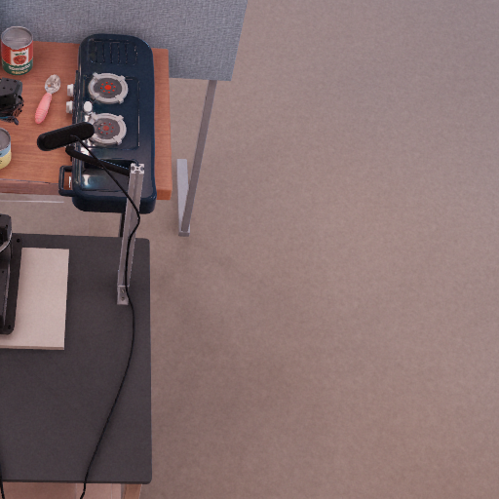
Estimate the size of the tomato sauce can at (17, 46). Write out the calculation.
True size ≈ 10.1 cm
Endpoints: (17, 26), (17, 75)
Size in pixels = 75 − 26 = 49 px
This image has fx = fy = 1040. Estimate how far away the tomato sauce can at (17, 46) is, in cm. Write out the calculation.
Distance = focal length × true size ÷ size in pixels = 1040 × 10.1 ÷ 49 = 214.4 cm
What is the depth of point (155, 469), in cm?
241.1
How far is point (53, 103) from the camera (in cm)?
216.0
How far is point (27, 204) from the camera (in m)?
2.871
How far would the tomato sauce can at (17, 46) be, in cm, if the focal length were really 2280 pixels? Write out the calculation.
Distance = focal length × true size ÷ size in pixels = 2280 × 10.1 ÷ 49 = 470.0 cm
